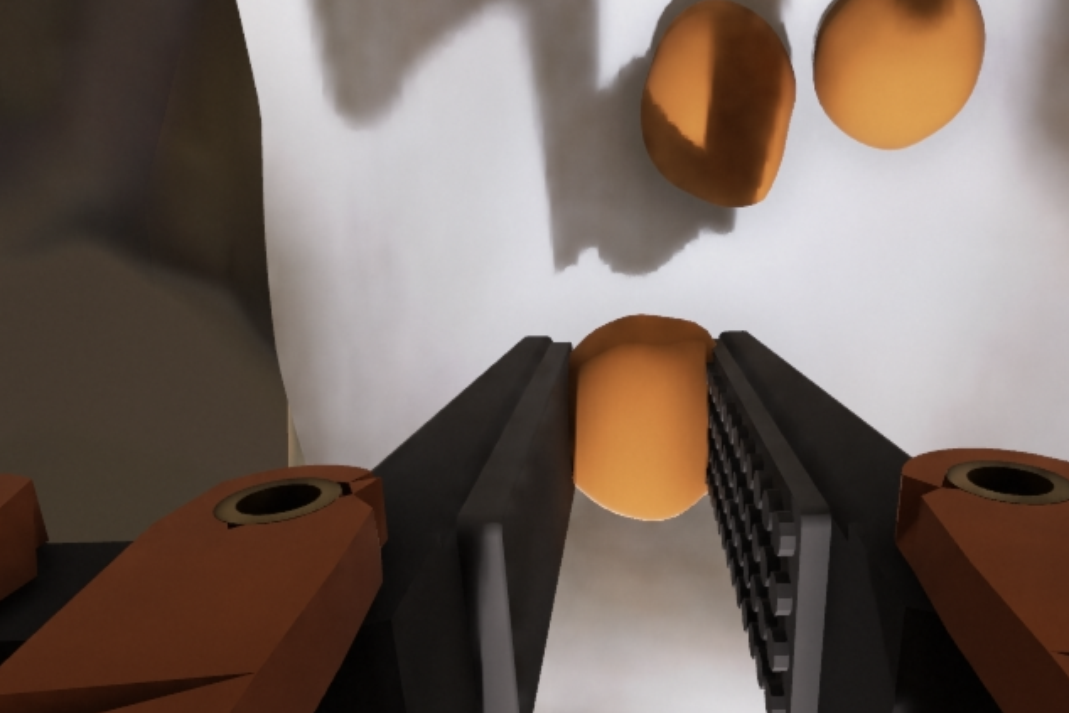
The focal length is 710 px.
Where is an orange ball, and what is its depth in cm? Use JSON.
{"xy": [643, 358], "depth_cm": 9.2}
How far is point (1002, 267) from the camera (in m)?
0.130
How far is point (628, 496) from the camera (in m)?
0.098
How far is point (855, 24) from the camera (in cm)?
11.5
